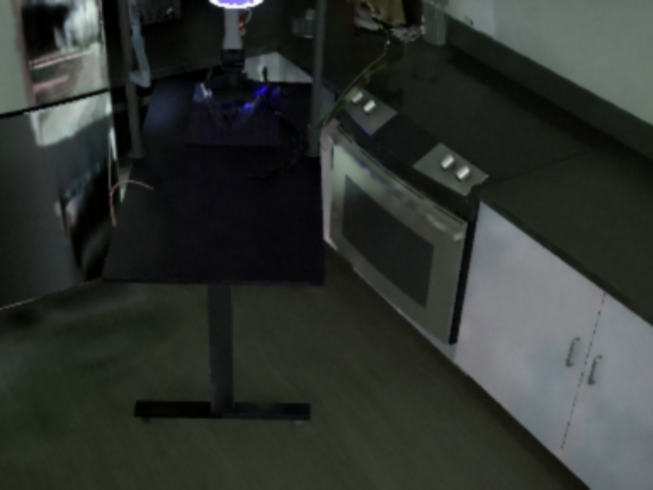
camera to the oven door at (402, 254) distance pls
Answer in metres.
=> 3.26
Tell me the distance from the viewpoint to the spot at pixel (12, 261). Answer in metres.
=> 3.42
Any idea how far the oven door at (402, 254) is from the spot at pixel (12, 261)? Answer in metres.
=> 1.44
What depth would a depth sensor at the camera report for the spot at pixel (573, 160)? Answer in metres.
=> 3.03
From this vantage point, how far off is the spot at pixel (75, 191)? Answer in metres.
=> 3.41
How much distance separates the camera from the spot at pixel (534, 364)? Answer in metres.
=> 2.93
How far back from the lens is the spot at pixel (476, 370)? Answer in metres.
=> 3.21
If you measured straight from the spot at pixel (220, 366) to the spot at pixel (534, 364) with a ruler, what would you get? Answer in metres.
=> 1.00
